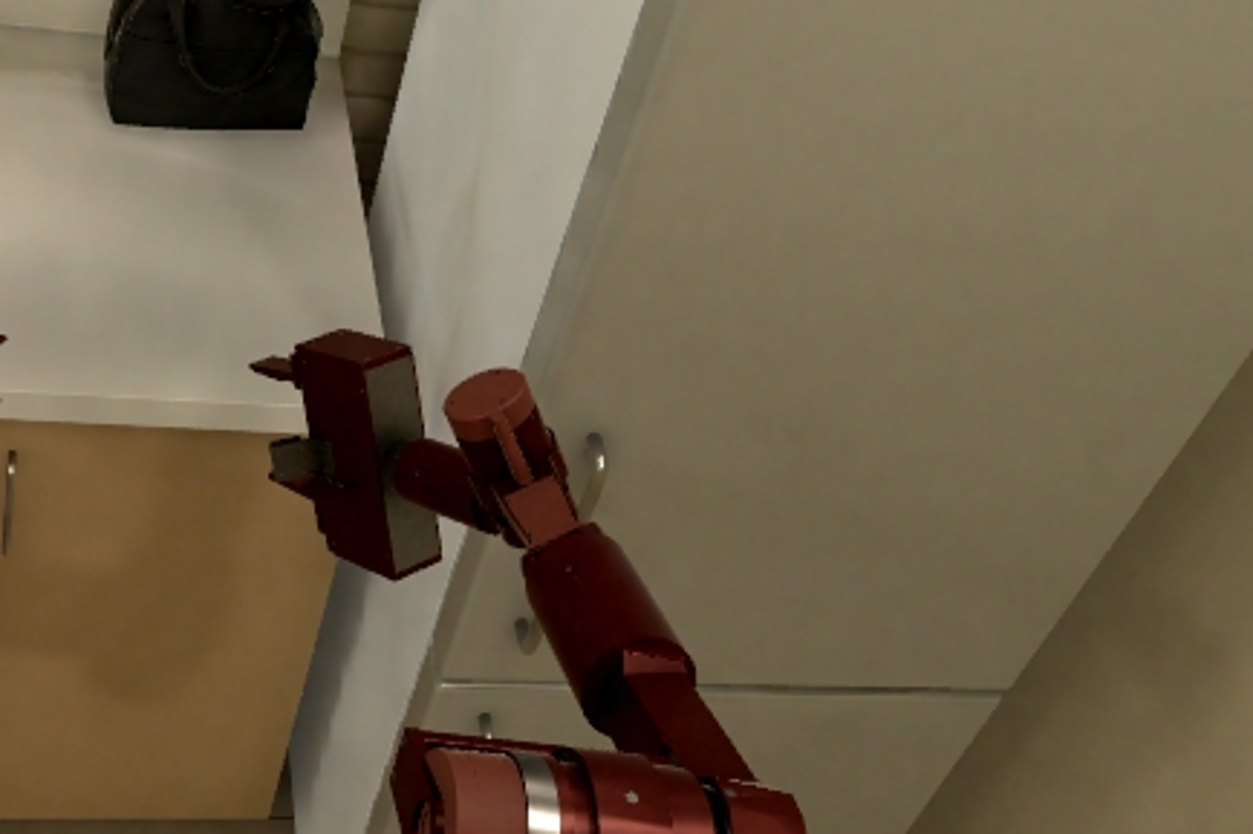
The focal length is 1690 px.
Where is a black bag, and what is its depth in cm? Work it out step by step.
Pixel: (249, 70)
Edge pixels: (103, 37), (319, 37)
Apparent size = 319 − 103 = 216 px
Real size ≈ 25.2 cm
Depth = focal length × real size / apparent size = 1690 × 25.2 / 216 = 197.2 cm
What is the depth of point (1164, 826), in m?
1.79
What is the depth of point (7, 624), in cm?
188.4
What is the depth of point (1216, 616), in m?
1.74
